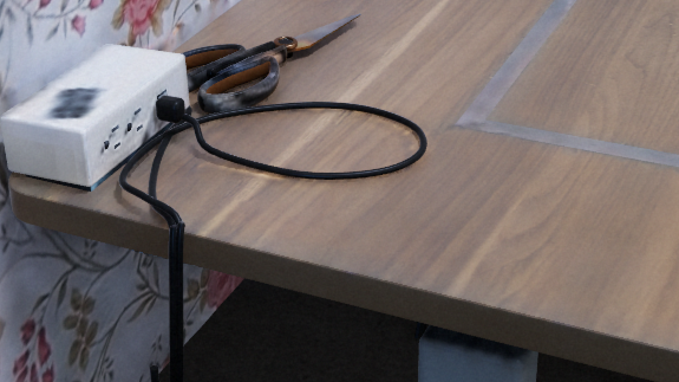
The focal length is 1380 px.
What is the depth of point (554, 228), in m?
0.88
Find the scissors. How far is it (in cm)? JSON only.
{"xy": [221, 68], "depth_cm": 108.6}
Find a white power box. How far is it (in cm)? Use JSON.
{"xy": [103, 112], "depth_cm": 94.7}
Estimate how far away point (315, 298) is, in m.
2.38
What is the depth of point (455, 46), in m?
1.13
